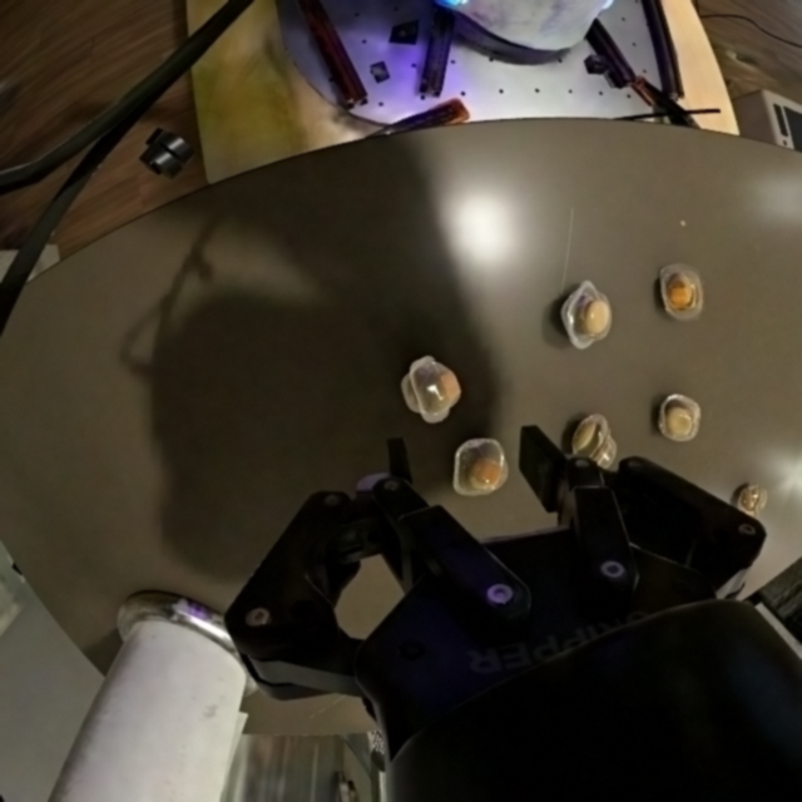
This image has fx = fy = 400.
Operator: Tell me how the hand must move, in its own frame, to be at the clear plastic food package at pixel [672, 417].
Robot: 195 mm to the right / 21 mm down / 80 mm forward
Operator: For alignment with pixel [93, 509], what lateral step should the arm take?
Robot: 313 mm to the left
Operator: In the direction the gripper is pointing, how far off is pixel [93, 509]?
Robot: approximately 105 mm
